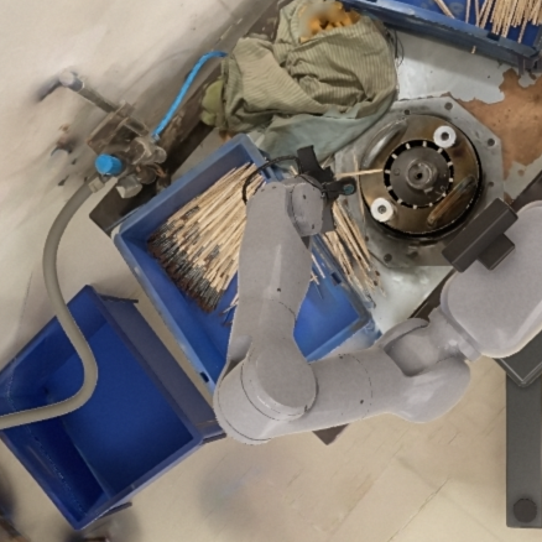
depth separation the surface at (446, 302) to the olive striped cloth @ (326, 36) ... 0.49 metres
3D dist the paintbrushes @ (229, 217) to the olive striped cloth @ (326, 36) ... 0.38 metres
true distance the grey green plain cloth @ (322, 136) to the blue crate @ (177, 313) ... 0.43 metres
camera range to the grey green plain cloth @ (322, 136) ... 2.03 metres
